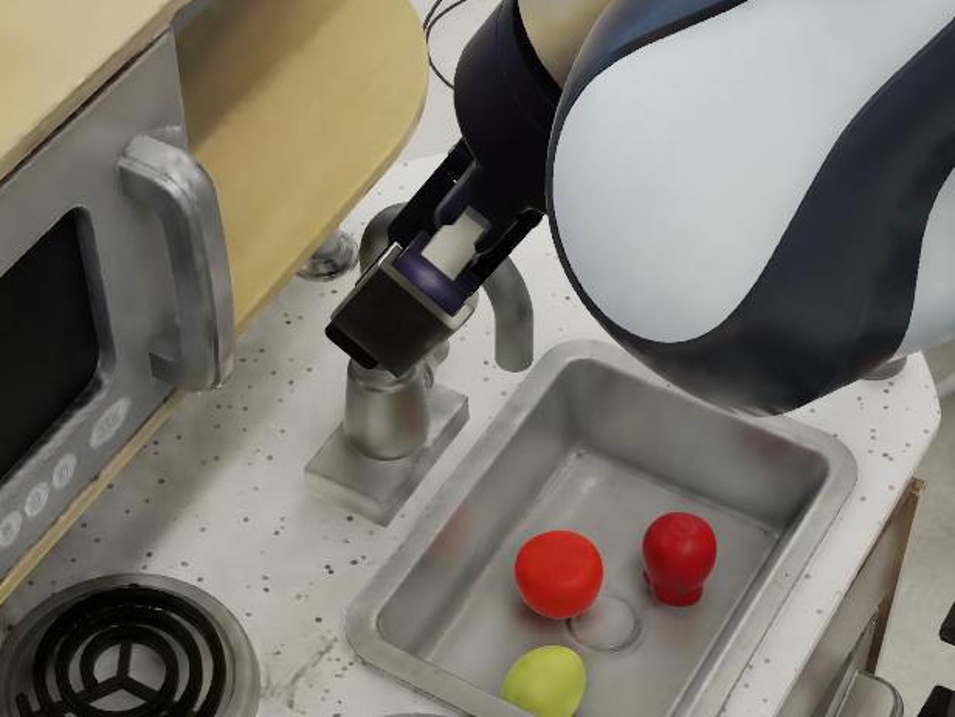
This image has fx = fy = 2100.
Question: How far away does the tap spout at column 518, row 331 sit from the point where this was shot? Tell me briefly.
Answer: That's 99.8 cm.

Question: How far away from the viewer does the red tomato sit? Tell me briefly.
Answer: Approximately 112.3 cm.

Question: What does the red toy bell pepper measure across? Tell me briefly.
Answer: Around 3.8 cm across.

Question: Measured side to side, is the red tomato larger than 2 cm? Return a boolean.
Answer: true

